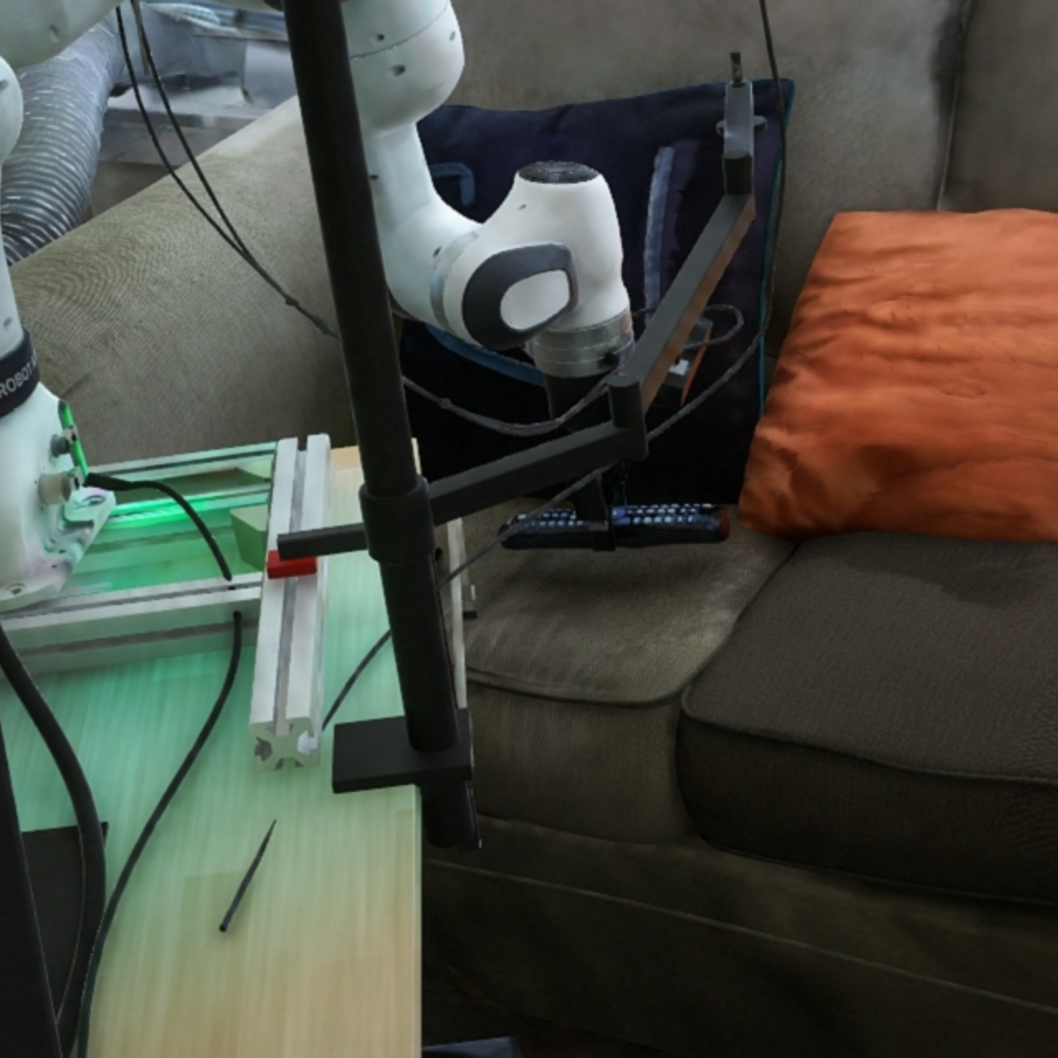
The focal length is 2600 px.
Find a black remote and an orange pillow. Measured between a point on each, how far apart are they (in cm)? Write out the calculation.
Black remote: at (683, 523), depth ≈ 230.6 cm
Orange pillow: at (890, 427), depth ≈ 230.8 cm
Difference across the image ≈ 20.2 cm
Depth difference = 230.8 − 230.6 = 0.2 cm
Distance = √(difference across the image² + depth difference²) = √(20.2² + 0.2²) = 20.2 cm
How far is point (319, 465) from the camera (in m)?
1.943
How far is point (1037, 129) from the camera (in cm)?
241.6
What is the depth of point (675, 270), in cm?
243.4
